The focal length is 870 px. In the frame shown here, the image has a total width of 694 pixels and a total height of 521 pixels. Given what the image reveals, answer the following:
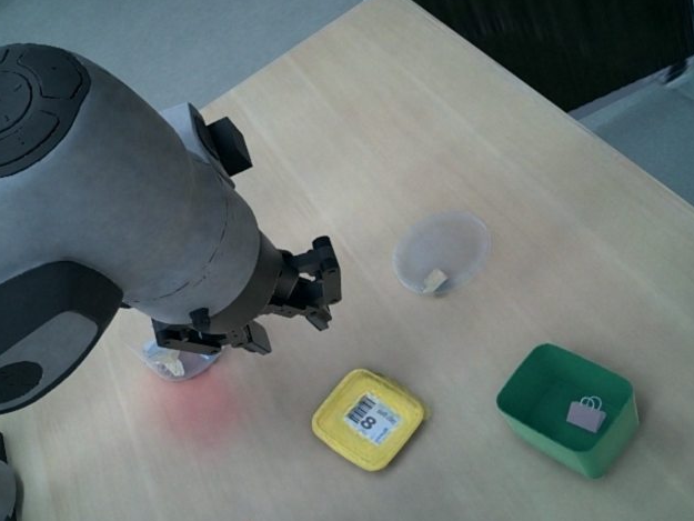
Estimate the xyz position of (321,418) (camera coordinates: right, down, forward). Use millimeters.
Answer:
(-23, 141, 774)

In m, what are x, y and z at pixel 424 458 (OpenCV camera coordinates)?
(0.064, 0.163, 0.715)

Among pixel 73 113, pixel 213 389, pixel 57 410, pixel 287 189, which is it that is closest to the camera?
pixel 73 113

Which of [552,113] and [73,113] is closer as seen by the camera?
[73,113]

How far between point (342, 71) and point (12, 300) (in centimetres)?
79.9

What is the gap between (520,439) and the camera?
27.20 inches

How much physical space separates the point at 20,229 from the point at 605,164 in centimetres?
61.9

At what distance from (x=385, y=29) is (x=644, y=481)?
0.70 m

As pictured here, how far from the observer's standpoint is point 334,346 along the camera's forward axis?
0.83 metres

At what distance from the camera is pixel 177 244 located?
42.4 centimetres

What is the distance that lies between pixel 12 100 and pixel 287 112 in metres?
0.77

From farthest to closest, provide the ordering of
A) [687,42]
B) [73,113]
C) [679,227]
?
[687,42]
[679,227]
[73,113]

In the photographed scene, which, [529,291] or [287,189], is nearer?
[529,291]

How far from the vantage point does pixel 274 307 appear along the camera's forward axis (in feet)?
1.85

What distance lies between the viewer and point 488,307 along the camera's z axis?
78.6 centimetres

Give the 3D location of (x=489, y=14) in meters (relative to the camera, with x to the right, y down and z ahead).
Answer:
(0.265, -0.457, 1.619)

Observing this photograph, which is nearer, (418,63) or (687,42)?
(418,63)

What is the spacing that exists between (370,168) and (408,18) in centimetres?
26.9

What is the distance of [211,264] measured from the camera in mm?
449

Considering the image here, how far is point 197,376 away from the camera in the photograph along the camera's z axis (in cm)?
87.8

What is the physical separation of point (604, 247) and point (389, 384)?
228mm

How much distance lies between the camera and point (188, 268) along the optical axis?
0.44 metres

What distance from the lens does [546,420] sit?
0.69 meters
